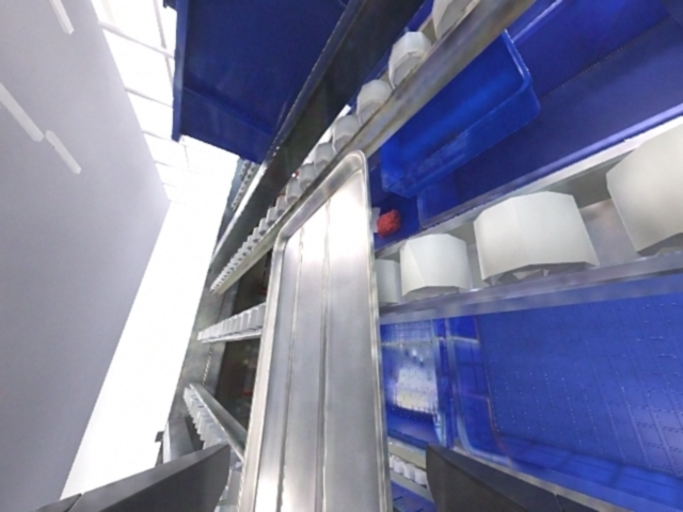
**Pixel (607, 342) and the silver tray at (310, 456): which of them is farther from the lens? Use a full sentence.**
Between pixel (607, 342) and the silver tray at (310, 456), the greater distance from the camera belongs to pixel (607, 342).

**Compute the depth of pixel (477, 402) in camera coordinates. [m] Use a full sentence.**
The distance between the camera and pixel (477, 402) comes out to 0.513 m.

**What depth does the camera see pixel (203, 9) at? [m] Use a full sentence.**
From the viewpoint of this photo, pixel (203, 9) is 0.301 m away.

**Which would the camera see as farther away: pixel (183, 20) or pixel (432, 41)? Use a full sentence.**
Comparing pixel (183, 20) with pixel (432, 41), the object at greater depth is pixel (183, 20).

